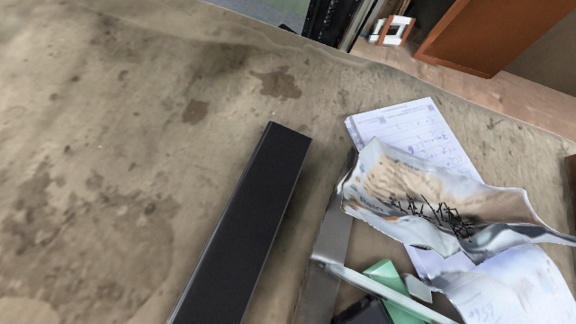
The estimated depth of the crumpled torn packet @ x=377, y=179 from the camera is 0.170 metres.
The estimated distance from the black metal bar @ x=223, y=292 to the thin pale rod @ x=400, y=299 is 0.121 metres.
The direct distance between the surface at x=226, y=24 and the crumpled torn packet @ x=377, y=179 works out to 0.225 metres.
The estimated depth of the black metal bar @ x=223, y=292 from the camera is 0.132 metres.
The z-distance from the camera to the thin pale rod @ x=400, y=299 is 0.147 metres.
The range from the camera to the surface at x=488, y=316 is 0.147 metres.
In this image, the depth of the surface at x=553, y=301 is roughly 0.162 metres.
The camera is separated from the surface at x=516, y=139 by 0.250 metres.
